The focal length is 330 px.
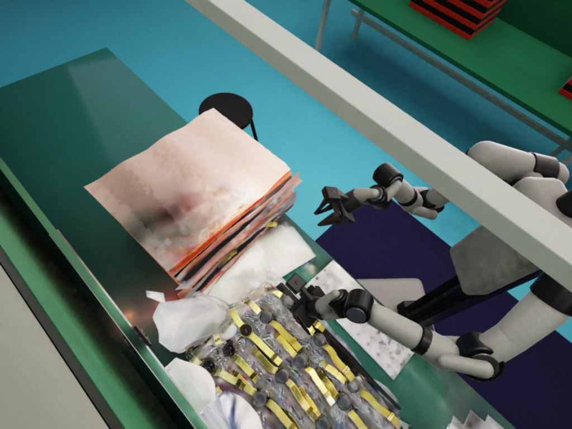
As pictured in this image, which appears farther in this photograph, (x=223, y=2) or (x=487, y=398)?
(x=487, y=398)

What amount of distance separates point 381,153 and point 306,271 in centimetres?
165.6

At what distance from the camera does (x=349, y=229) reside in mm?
2207

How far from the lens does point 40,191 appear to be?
4.185 ft

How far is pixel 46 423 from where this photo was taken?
36.5cm

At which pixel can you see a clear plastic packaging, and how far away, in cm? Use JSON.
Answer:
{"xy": [247, 316], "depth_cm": 100.8}

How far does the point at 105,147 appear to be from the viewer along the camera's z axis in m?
1.415

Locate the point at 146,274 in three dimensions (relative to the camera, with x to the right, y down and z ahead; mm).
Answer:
(-485, 209, 1163)

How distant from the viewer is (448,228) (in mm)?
2311

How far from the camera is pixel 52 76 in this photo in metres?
1.586

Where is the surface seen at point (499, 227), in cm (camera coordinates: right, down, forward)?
(30.9, 1.9, 48.5)

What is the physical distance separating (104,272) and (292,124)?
1.871 metres

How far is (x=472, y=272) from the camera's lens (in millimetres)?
1026

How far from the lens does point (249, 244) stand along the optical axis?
1.163 meters

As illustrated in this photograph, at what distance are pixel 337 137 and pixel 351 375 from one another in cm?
199.5

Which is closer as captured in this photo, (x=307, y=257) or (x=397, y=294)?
(x=307, y=257)

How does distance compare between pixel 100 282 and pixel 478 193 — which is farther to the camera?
pixel 100 282

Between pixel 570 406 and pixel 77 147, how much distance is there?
2772 mm
